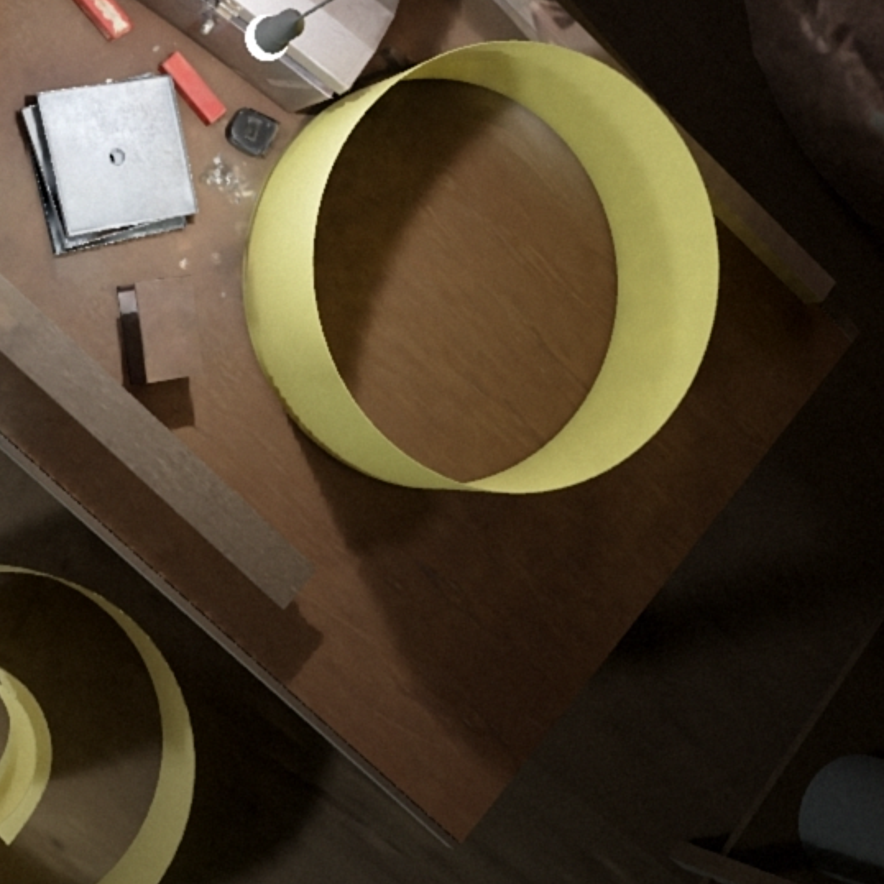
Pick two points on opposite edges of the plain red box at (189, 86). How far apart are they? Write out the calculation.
True size ~ 12.5 cm
Edge pixels: (167, 59), (216, 118)
Size in pixels = sqrt((216 - 167)**2 + (118 - 59)**2) = 77 px
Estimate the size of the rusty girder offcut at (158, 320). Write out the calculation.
True size ~ 16.5 cm
Edge pixels: (153, 279), (167, 379)
Size in pixels = sqrt((167 - 153)**2 + (379 - 279)**2) = 101 px
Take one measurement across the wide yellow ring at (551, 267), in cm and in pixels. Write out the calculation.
True size ~ 81.6 cm
Edge pixels: (243, 267), (719, 267)
Size in pixels = 719 - 243 = 476 px
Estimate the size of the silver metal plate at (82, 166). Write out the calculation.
True size ~ 23.1 cm
Edge pixels: (104, 84), (131, 224)
Size in pixels = sqrt((131 - 104)**2 + (224 - 84)**2) = 143 px
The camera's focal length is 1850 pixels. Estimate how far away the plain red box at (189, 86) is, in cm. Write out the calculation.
Depth = focal length * true size / size in pixels = 1850 * 12.5 / 77 = 300.3 cm
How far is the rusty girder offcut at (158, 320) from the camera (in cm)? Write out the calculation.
Depth = focal length * true size / size in pixels = 1850 * 16.5 / 101 = 302.2 cm
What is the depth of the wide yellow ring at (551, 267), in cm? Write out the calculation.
Depth = focal length * true size / size in pixels = 1850 * 81.6 / 476 = 317.1 cm
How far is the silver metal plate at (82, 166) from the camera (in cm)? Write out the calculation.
Depth = focal length * true size / size in pixels = 1850 * 23.1 / 143 = 298.8 cm
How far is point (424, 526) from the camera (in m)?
3.35
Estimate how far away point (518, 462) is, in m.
3.41
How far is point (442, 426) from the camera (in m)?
3.35
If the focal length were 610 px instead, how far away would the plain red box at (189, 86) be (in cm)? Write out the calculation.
Depth = focal length * true size / size in pixels = 610 * 12.5 / 77 = 99.0 cm
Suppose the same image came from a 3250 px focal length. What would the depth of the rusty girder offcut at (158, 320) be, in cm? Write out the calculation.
Depth = focal length * true size / size in pixels = 3250 * 16.5 / 101 = 530.9 cm
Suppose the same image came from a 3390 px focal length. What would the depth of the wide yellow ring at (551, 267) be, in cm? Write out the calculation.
Depth = focal length * true size / size in pixels = 3390 * 81.6 / 476 = 581.1 cm
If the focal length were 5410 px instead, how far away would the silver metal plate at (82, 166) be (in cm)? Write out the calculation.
Depth = focal length * true size / size in pixels = 5410 * 23.1 / 143 = 873.9 cm
